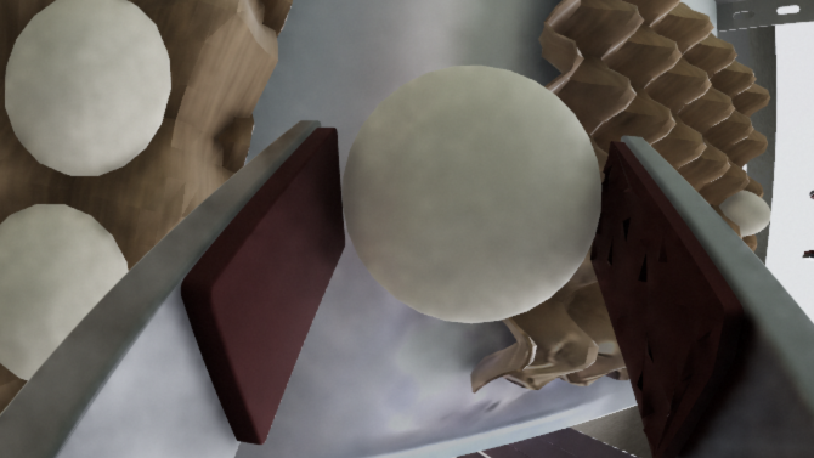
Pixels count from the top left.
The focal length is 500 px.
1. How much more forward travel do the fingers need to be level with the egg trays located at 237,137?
2.5 inches
